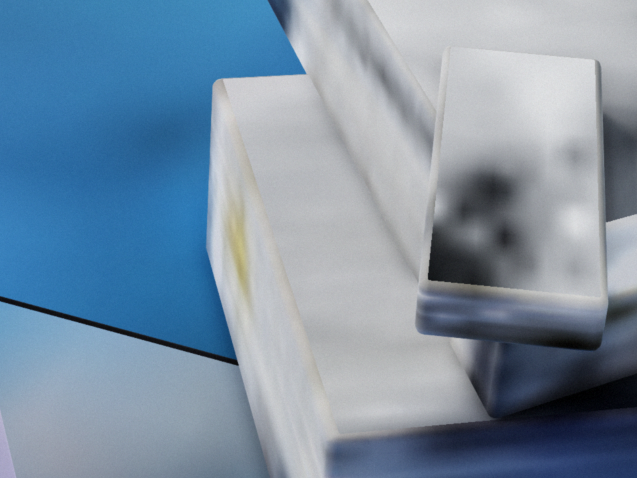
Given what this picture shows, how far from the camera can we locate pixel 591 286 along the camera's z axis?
32.7 centimetres

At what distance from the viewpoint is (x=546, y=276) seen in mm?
329

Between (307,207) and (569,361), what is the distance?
0.082 metres

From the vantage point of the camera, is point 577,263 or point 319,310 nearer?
point 577,263

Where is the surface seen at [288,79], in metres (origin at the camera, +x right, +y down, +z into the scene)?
(-0.008, -0.040, 0.478)

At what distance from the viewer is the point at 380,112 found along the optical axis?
1.393 ft

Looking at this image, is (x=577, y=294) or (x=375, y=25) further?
(x=375, y=25)

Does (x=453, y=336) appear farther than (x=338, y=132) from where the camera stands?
No

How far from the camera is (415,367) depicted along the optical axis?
1.273ft

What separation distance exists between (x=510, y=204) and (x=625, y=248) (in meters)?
0.033

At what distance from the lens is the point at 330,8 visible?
0.454 metres

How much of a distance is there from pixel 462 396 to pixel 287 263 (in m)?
0.055

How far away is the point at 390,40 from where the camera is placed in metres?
0.416

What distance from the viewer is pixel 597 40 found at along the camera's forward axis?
421 millimetres

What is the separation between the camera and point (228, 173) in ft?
1.514

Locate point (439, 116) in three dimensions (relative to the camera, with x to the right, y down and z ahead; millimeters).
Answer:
(23, -24, 370)

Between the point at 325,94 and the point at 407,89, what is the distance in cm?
6.5
